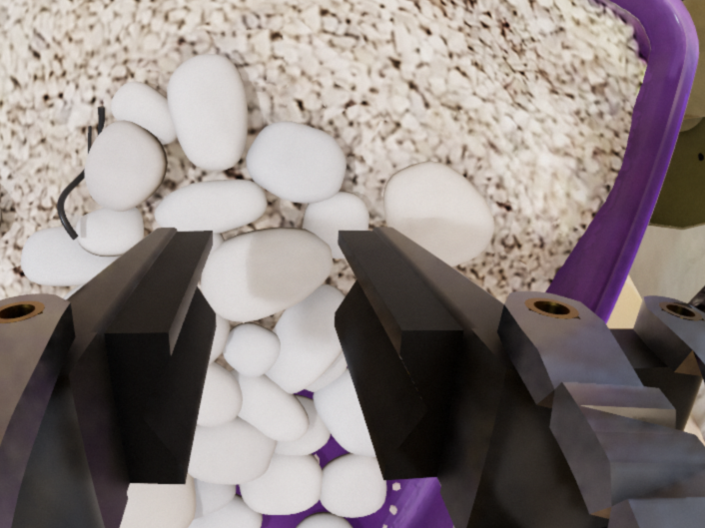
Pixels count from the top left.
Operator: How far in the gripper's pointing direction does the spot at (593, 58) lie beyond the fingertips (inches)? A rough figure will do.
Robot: 2 in
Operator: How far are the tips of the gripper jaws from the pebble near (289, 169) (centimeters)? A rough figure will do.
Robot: 4 cm
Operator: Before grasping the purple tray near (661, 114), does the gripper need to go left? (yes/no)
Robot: no
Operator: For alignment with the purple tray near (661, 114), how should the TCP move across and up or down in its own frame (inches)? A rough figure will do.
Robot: right: 5 in, up: 2 in
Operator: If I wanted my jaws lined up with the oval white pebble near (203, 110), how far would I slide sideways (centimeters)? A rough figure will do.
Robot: left: 2 cm
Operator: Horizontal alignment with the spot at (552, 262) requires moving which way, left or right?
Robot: right
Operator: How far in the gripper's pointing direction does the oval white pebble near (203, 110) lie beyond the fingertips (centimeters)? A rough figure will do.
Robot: 4 cm
